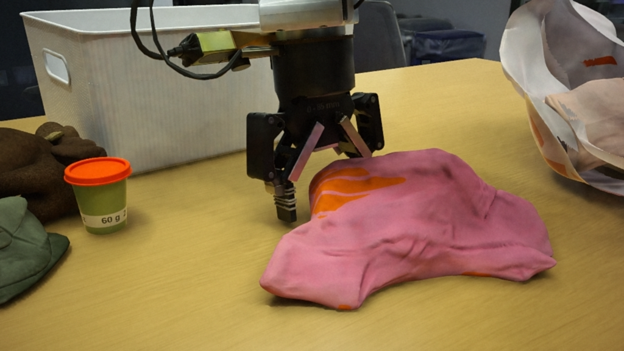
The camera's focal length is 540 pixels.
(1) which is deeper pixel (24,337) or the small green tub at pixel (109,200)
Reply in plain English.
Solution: Of the two, pixel (24,337) and the small green tub at pixel (109,200), the farther is the small green tub at pixel (109,200).
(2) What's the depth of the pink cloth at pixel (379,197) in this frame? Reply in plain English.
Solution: The camera sees the pink cloth at pixel (379,197) at a depth of 44.6 centimetres.
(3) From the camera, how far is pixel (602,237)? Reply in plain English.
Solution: The estimated depth of pixel (602,237) from the camera is 48.6 centimetres.
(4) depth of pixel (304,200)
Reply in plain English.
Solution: Pixel (304,200) sits 55.6 centimetres from the camera.
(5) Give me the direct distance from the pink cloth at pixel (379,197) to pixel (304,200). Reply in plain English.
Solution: The Euclidean distance from the pink cloth at pixel (379,197) to pixel (304,200) measures 12.8 centimetres.
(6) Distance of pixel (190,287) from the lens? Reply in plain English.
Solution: The depth of pixel (190,287) is 40.4 centimetres.
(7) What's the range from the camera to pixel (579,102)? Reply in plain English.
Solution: The depth at pixel (579,102) is 59.4 centimetres.
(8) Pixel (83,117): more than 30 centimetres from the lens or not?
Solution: yes
